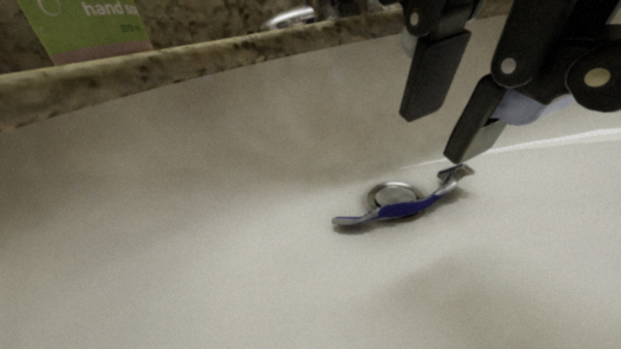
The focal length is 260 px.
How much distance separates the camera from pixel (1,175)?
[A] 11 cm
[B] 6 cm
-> [A]
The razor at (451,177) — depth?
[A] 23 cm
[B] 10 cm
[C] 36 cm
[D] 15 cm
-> [A]
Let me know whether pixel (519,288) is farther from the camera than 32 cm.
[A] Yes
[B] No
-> [B]
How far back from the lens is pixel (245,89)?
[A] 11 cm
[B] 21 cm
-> [B]
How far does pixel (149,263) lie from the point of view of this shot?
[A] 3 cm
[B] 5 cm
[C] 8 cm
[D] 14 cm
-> [D]
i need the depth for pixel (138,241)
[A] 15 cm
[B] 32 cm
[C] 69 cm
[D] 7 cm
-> [A]
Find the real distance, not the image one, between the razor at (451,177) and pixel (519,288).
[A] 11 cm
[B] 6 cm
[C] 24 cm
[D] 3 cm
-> [A]
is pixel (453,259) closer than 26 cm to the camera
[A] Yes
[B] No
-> [A]
